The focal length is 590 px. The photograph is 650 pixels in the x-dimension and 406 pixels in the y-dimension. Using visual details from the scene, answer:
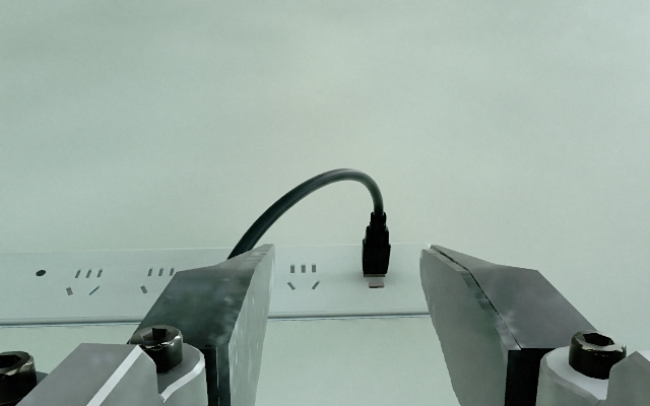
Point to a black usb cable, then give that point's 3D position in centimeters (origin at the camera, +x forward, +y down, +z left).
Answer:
(359, 175), at (26.6, -1.3, -1.5)

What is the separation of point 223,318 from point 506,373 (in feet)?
0.114

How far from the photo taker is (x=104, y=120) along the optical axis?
0.501m

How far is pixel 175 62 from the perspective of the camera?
0.597 metres

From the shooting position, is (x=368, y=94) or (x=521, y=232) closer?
(x=521, y=232)

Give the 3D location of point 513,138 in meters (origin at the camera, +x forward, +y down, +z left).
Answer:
(0.479, -0.053, -0.153)

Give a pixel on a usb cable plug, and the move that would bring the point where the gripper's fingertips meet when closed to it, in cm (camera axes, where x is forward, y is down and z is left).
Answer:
(373, 260), offset (20.6, 2.0, -2.2)

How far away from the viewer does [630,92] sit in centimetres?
54.6

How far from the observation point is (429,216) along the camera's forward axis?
396 millimetres

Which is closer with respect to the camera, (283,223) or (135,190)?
(283,223)

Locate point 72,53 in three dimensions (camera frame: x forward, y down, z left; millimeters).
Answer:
(615, -157, 264)

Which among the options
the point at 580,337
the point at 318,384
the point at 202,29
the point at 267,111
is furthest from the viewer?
the point at 202,29

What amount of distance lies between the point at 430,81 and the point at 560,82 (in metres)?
0.124

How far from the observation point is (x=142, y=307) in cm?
32.4

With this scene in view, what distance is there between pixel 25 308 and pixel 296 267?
151mm

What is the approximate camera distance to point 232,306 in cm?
7.8

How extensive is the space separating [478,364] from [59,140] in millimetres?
464

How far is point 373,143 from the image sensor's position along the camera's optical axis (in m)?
0.471

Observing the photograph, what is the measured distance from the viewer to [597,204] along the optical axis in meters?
0.407
